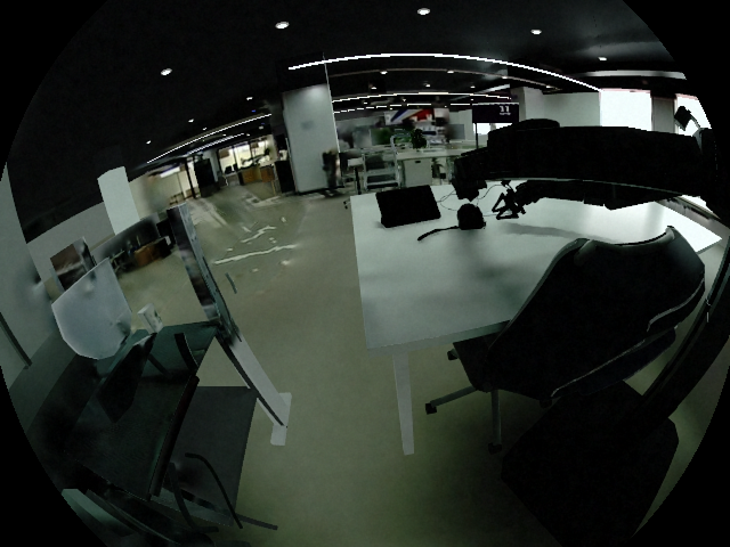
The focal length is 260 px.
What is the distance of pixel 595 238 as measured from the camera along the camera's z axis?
2.163ft

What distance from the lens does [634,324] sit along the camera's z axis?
0.622 ft

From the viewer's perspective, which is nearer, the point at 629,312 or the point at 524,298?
the point at 629,312

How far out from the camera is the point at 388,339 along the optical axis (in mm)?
453

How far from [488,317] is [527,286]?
6.15 inches

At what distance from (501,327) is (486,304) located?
61 millimetres

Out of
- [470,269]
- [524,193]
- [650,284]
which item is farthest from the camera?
[524,193]

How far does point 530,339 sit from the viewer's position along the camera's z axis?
14.84 inches

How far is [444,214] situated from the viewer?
99.3 cm

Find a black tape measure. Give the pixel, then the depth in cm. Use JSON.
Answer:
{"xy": [470, 218], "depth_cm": 80.9}

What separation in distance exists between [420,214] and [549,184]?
1.613ft

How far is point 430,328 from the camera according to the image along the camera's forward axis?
45.9 cm

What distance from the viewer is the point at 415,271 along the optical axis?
641 millimetres

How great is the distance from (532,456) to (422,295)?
2.166 feet

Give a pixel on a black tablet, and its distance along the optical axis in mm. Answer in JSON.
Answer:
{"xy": [390, 202], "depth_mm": 943}

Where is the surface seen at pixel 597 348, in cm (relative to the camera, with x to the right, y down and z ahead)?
(32.4, 10.4, 24.8)

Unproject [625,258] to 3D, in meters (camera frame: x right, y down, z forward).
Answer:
(0.347, -0.021, 0.220)

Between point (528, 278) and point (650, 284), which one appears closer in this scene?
point (650, 284)

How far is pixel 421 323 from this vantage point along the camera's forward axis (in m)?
0.476
